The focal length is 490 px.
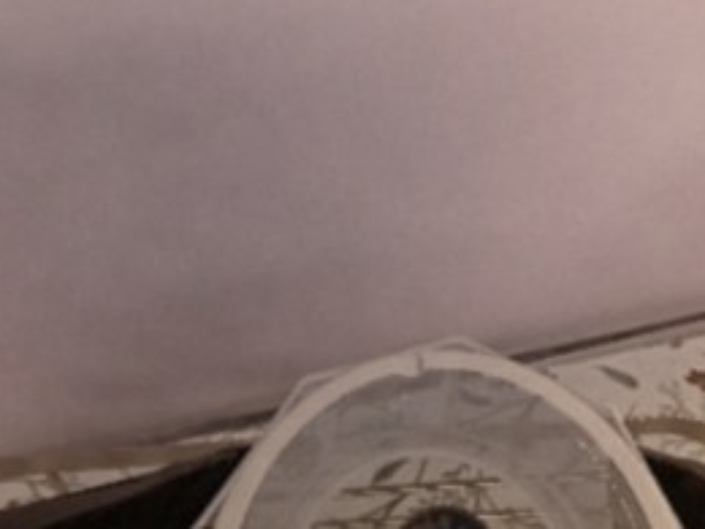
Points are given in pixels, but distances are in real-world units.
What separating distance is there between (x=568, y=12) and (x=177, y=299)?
0.238 metres

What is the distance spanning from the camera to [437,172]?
25.1cm

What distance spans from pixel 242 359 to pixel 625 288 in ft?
0.917

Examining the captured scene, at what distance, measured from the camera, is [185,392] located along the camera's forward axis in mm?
325

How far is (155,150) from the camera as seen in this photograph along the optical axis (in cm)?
21.9

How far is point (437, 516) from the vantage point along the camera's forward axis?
0.201ft

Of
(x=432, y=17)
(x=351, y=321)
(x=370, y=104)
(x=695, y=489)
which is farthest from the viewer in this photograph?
(x=351, y=321)

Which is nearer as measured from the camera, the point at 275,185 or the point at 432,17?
the point at 432,17

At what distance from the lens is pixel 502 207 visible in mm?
274

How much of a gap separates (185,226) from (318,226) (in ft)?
0.207

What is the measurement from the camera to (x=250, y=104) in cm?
21.2

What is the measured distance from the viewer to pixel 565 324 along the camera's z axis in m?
0.363

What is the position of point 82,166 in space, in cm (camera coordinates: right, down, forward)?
(-10.8, -4.0, 21.8)

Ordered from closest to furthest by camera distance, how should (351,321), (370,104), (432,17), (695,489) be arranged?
(695,489) → (432,17) → (370,104) → (351,321)

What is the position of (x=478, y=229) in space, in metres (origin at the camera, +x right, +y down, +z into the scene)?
(0.076, -0.021, 0.282)

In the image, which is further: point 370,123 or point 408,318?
point 408,318

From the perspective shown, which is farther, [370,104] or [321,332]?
[321,332]

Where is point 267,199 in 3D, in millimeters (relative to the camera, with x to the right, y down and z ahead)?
(-39, -31, 244)

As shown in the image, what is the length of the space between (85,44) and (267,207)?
0.306 feet

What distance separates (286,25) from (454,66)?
74 mm

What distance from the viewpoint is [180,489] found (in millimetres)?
64

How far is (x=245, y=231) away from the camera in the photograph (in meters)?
0.254

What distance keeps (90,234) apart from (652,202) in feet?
1.039
